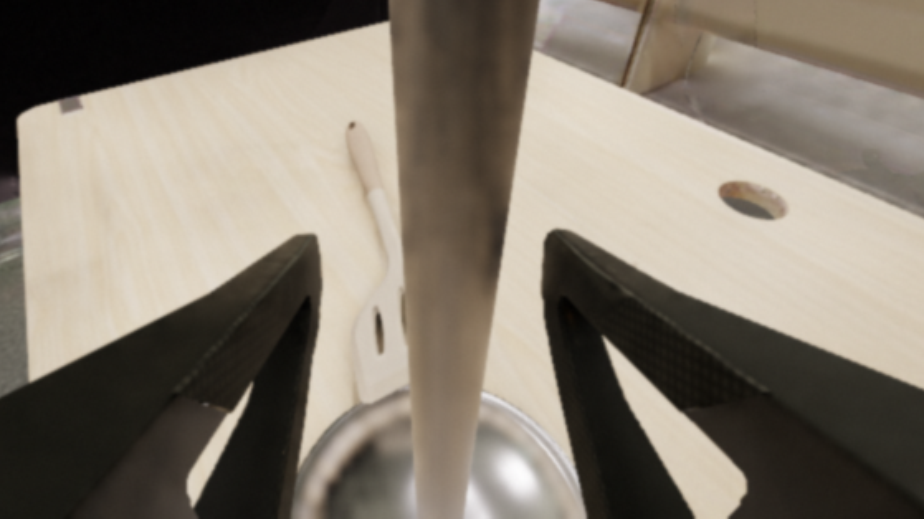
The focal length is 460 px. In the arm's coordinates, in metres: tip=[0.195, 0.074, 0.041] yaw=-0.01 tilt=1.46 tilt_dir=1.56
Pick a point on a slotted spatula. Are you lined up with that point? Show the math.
Slotted spatula: pixel (385, 379)
Going straight down, the gripper lands at: (426, 386)
Error right in the picture ≈ -0.017 m
Error up in the picture ≈ 0.048 m
Picture right, in the arm's axes = (cos(yaw), sin(yaw)) = (cos(-0.01), sin(-0.01)) = (1.000, -0.010)
Picture up, in the arm's axes = (-sin(yaw), cos(yaw)) = (0.010, 1.000)
Move = error right × picture right + error up × picture up = -0.017 × (1.000, -0.010) + 0.048 × (0.010, 1.000) = (-0.017, 0.048) m
New position = tip + move = (0.195, 0.074) + (-0.017, 0.048) = (0.178, 0.122) m
Length of the move = √((-0.017)² + 0.048²) = 0.051 m
Lined up (within 0.02 m)? 0.051 ≥ 0.02, so no
